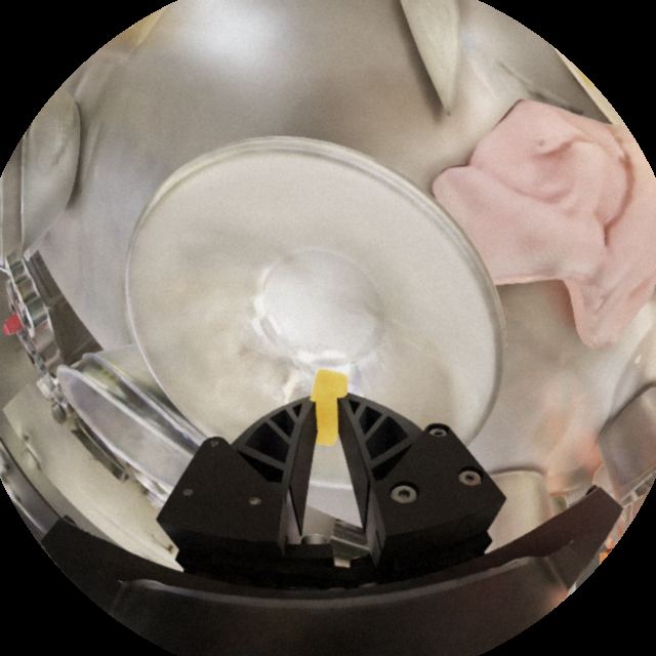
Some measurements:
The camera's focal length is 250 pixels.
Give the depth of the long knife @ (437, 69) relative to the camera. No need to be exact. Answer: 6 cm, roughly.
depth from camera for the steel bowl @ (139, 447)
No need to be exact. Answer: That's 23 cm.
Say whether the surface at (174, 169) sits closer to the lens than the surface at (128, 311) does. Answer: no
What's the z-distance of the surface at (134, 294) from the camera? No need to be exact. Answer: Somewhere near 9 cm.
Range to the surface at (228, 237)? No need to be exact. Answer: Around 12 cm.
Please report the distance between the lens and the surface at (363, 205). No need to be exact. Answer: 9 cm from the camera.
